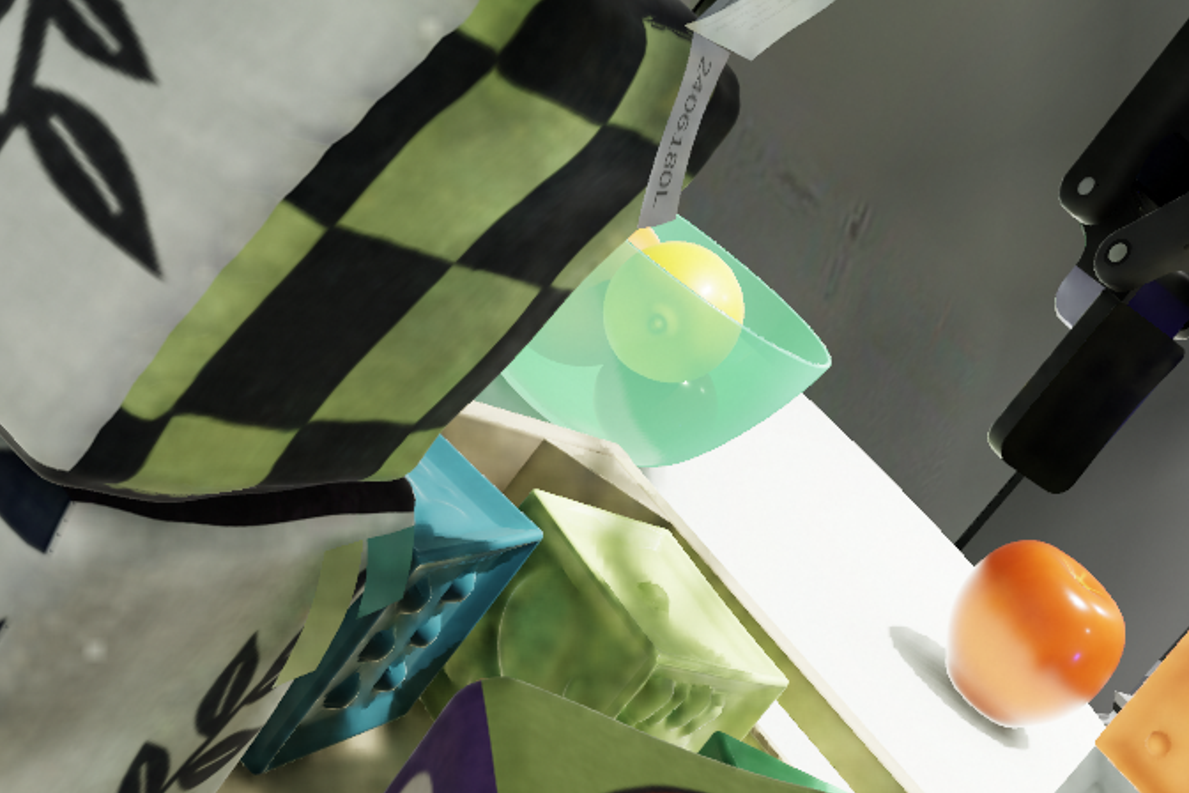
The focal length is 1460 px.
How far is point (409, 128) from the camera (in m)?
0.141
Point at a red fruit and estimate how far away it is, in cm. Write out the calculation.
Pixel: (1030, 616)
Endpoints: (966, 700), (1091, 575)
Apparent size = √((1091 - 966)² + (700 - 575)²) = 177 px
True size ≈ 7.9 cm
Depth = focal length · true size / apparent size = 1460 · 7.9 / 177 = 65.2 cm
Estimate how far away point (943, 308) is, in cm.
219.1
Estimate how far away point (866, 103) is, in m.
1.757
